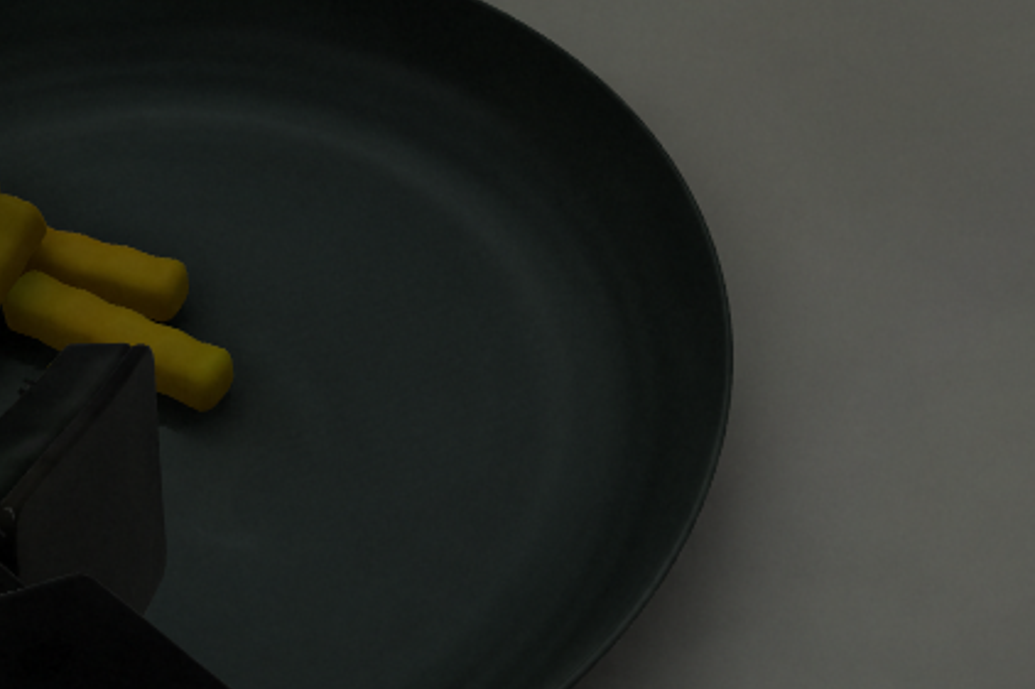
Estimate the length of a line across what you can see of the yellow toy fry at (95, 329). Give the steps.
Actual size: about 5.4 cm
Endpoints: (7, 291), (228, 387)
Size in pixels = sqrt((228 - 7)^2 + (387 - 291)^2) = 241 px
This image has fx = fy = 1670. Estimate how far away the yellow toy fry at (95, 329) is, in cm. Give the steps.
Distance from the camera = focal length * actual size / size in pixels = 1670 * 5.4 / 241 = 37.4 cm
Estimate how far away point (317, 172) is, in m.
0.423
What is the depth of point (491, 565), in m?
0.348
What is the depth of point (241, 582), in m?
0.340
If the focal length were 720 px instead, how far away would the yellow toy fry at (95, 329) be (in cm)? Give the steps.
Distance from the camera = focal length * actual size / size in pixels = 720 * 5.4 / 241 = 16.1 cm
